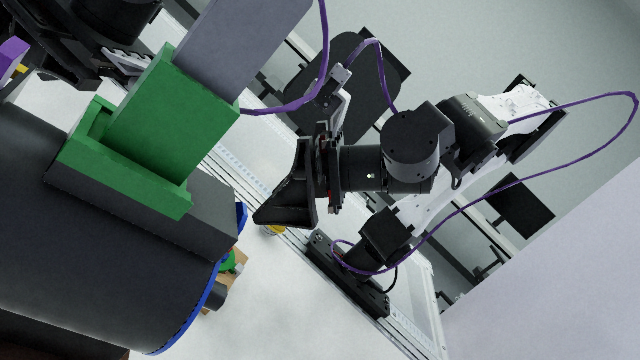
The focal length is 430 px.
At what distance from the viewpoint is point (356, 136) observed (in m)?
2.30

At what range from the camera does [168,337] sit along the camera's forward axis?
0.859 ft

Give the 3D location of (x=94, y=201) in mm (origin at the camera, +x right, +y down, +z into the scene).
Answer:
(-119, 11, 229)

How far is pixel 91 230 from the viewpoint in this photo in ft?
0.75

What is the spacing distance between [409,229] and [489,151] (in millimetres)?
265

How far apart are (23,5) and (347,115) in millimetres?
1976

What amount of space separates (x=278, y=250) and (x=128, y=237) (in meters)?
0.48

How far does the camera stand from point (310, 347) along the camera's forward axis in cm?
58.4

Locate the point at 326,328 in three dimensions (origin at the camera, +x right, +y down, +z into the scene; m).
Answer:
(0.010, 0.222, 0.647)

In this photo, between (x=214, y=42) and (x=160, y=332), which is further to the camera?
(x=160, y=332)

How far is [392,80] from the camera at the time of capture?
224.1 centimetres

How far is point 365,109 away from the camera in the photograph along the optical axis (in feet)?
7.44

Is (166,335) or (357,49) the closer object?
(166,335)

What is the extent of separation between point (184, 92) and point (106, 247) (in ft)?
0.31

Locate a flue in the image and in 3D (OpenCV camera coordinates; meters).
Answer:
(221, 29), at (-0.048, -0.074, 0.213)

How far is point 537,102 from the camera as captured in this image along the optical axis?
2.001ft

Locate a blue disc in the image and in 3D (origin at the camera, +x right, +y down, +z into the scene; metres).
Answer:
(211, 302), at (-0.078, 0.088, 0.310)

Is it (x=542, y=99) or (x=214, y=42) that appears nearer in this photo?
(x=214, y=42)

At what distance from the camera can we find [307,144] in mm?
452
